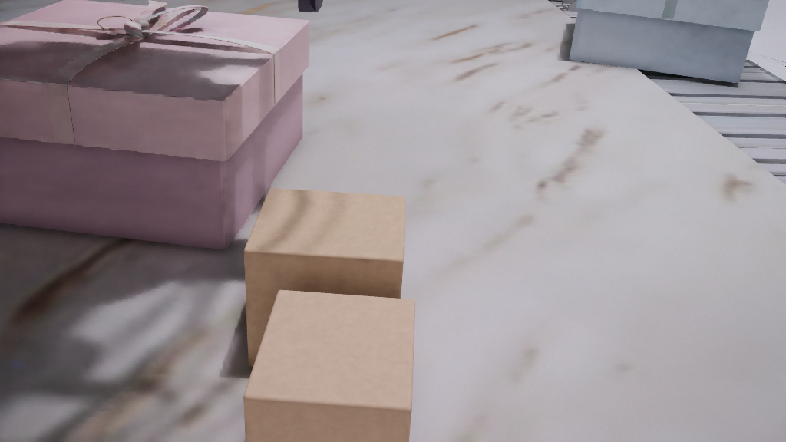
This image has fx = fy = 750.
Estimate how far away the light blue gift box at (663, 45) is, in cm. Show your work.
Real span ≈ 14.1 cm
Edge pixels: (574, 32), (746, 57)
Span in the image = √((746 - 574)² + (57 - 32)²) = 174 px
Distance from the camera = focal length × real span / span in the image = 750 × 14.1 / 174 = 60.8 cm
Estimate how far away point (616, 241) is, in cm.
36.9
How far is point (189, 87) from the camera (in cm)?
31.7
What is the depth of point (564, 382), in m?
0.27
